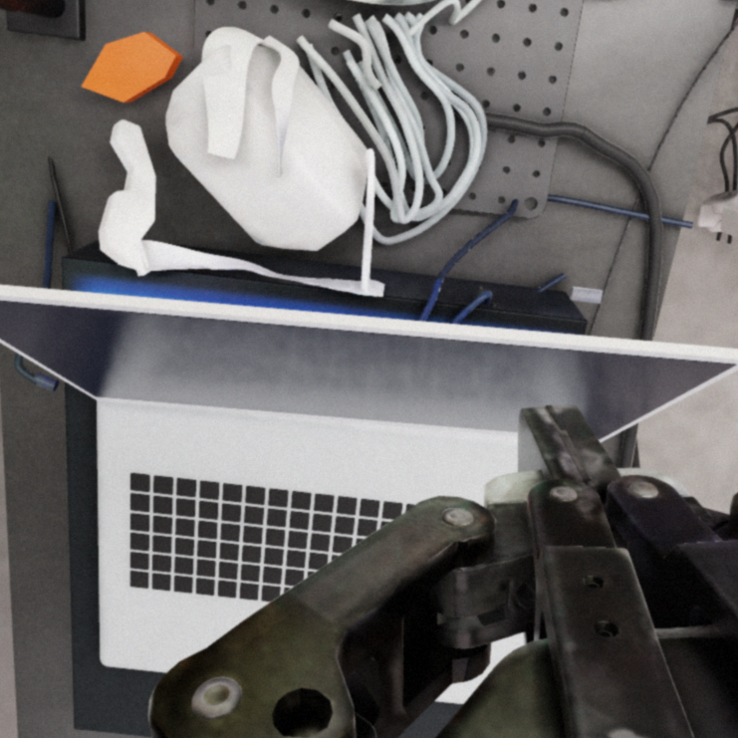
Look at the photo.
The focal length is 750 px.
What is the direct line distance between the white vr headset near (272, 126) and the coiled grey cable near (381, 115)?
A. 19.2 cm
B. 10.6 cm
B
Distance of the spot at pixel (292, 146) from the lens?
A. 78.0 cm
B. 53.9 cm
B
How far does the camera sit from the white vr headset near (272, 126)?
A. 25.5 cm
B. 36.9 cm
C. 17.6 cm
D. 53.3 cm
D
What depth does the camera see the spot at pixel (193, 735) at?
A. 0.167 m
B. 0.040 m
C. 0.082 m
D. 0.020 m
C
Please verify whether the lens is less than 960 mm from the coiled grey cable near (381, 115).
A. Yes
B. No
A
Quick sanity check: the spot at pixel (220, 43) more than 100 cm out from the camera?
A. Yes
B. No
B
